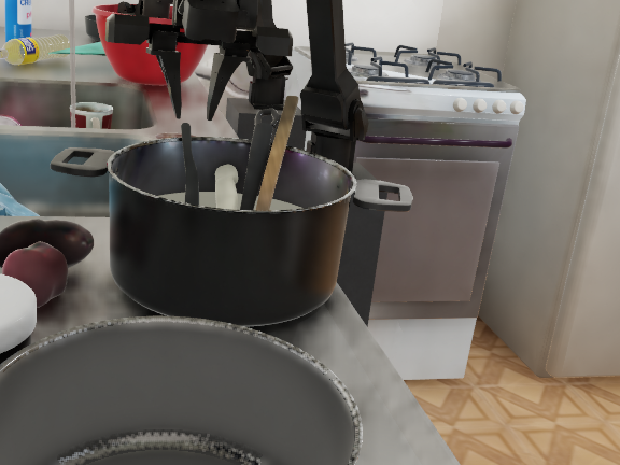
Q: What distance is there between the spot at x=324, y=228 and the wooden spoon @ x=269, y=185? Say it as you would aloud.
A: One hundred twenty-eight millimetres
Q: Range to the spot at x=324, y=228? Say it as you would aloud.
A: Seven hundred twenty-seven millimetres
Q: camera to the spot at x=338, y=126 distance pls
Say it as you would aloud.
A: One thousand one hundred fifty-seven millimetres
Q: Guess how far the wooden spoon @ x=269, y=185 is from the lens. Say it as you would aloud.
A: Eight hundred thirty-four millimetres
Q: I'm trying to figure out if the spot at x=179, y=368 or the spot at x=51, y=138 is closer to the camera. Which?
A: The spot at x=179, y=368
